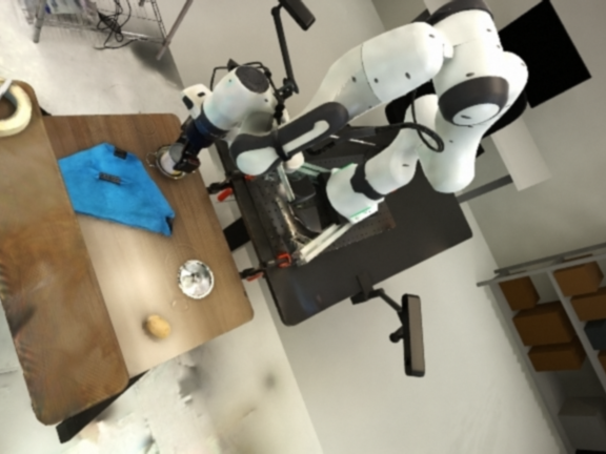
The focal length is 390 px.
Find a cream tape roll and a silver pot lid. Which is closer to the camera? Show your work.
Cream tape roll: pixel (15, 120), depth: about 71.9 cm
Silver pot lid: pixel (192, 280), depth: about 97.9 cm
Depths: 71.9 < 97.9
Answer: cream tape roll
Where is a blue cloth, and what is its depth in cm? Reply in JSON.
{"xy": [106, 195], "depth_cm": 92.1}
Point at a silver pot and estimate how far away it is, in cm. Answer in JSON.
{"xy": [161, 170], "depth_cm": 100.4}
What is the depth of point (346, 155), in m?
1.44
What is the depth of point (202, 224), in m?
1.06
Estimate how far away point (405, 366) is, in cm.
83.0
